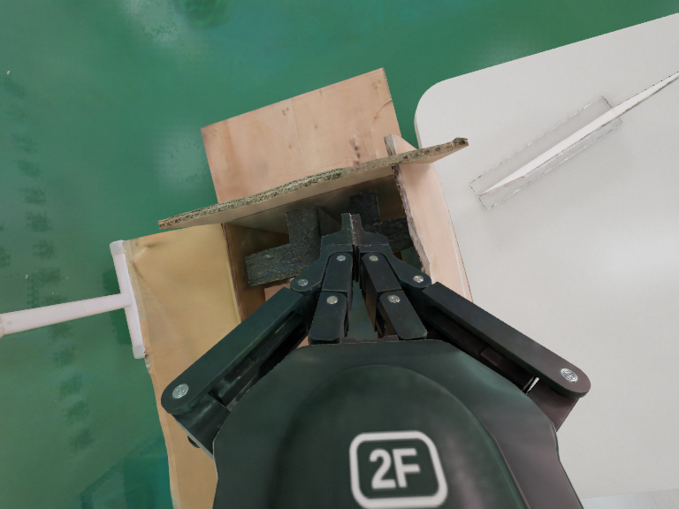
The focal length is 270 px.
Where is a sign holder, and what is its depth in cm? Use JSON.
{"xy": [496, 179], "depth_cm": 37.3}
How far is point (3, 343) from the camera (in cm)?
122.6
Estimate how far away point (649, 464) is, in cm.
35.8
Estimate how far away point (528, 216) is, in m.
0.371
